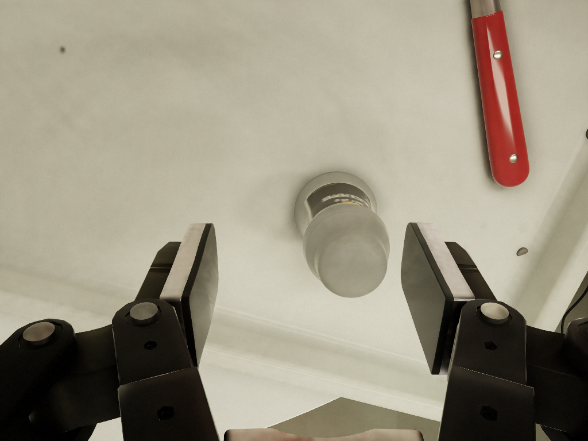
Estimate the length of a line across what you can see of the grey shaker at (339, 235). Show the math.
Physical size ≈ 3.6 cm
Edge pixels: (302, 249), (381, 220)
Apparent size = √((381 − 302)² + (249 − 220)²) = 84 px
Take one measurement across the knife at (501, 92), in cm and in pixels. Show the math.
Physical size ≈ 1.6 cm
Edge pixels: (481, 95), (516, 90)
Apparent size = √((516 − 481)² + (95 − 90)²) = 35 px
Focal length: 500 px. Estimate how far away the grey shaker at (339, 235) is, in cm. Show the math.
Depth = focal length × physical size ÷ apparent size = 500 × 3.6 ÷ 84 = 21.4 cm
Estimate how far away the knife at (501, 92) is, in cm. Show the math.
Depth = focal length × physical size ÷ apparent size = 500 × 1.6 ÷ 35 = 22.9 cm
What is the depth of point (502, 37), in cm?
22.9
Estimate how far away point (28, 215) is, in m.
0.263
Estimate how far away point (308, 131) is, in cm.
25.2
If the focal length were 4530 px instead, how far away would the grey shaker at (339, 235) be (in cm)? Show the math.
Depth = focal length × physical size ÷ apparent size = 4530 × 3.6 ÷ 84 = 194.1 cm
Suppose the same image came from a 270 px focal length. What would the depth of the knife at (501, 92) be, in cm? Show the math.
Depth = focal length × physical size ÷ apparent size = 270 × 1.6 ÷ 35 = 12.3 cm
